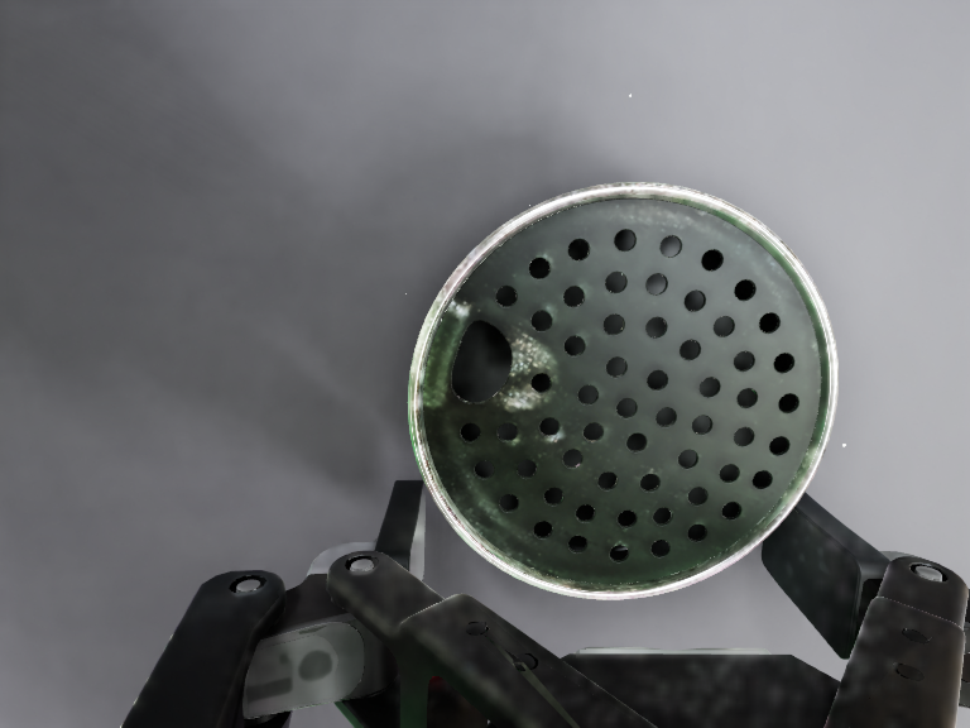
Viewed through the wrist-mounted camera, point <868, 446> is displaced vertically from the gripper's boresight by 0.01 metres up.
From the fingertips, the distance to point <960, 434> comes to 0.11 metres.
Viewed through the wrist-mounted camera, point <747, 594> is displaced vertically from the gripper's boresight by 0.03 metres down.
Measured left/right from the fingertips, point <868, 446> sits 0.08 metres right.
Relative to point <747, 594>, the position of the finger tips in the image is higher.
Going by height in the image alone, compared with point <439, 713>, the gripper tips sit higher.
